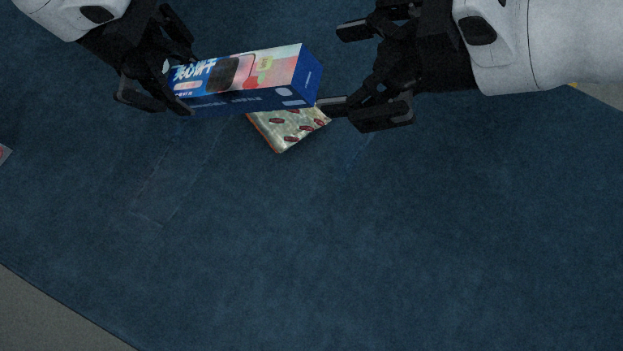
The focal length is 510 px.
<question>Looking at this photo, what's the depth of point <513, 186>?</question>
<answer>Approximately 80.9 cm.</answer>
<question>In the actual world, point <416, 190> is how far from point <315, 259>?</question>
<answer>Approximately 19.1 cm.</answer>
<question>in the picture how much farther away point <416, 190> is than point <154, 4></question>
<answer>Approximately 26.9 cm.</answer>
<question>Relative to the camera, is point <315, 259> nearer than point <166, 23>? True or false?</question>
<answer>False.</answer>
<question>So how far away from us is point <328, 289> in this picture?</question>
<answer>Approximately 74.1 cm.</answer>
<question>i need the depth for point <449, 282></question>
<answer>Approximately 75.2 cm.</answer>
<question>How distant is point <513, 186> from point <449, 282>?</question>
<answer>Approximately 19.0 cm.</answer>
